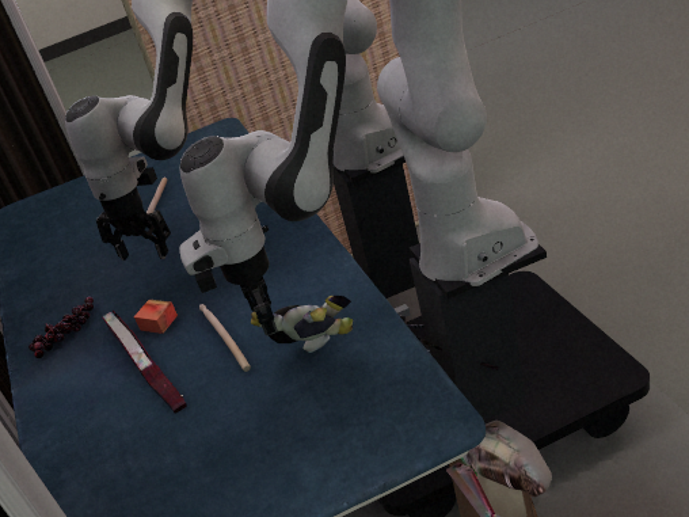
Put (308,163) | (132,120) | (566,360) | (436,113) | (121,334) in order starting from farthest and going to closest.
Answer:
(566,360), (121,334), (132,120), (436,113), (308,163)

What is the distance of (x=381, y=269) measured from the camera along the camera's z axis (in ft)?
7.099

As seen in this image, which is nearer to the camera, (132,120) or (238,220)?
(238,220)

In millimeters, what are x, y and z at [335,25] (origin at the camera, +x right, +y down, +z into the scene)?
(-13, -321, 1214)

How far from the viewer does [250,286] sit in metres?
1.340

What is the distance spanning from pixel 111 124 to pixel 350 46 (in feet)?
1.694

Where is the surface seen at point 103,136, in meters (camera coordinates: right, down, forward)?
(-0.436, -0.221, 1.568)

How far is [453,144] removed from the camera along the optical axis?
138.4cm

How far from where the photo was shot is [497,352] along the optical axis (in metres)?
1.727

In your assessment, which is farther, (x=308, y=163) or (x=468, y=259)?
(x=468, y=259)

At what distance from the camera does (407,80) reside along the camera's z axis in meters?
1.394

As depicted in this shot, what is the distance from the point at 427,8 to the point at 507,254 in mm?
502

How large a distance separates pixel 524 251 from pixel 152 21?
79.4cm

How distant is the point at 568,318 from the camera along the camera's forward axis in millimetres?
2299

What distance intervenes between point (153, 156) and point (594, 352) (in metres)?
1.215

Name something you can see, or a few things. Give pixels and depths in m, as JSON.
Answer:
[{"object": "orange block", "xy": [152, 316], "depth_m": 1.685}, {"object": "dark red folded fan", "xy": [159, 380], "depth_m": 1.566}]

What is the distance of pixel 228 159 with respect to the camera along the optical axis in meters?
1.228

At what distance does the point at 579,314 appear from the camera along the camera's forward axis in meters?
2.302
